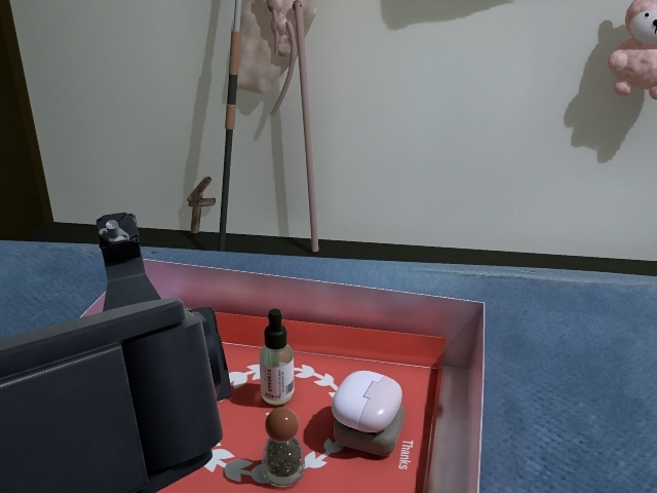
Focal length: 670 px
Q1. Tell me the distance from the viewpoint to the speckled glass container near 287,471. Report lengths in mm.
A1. About 468mm.

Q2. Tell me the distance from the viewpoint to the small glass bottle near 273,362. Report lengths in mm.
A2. About 525mm.

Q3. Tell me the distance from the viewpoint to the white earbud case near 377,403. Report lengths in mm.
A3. About 490mm.

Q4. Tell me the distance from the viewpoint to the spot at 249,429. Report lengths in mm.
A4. About 527mm.

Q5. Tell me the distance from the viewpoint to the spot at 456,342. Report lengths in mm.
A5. About 584mm.

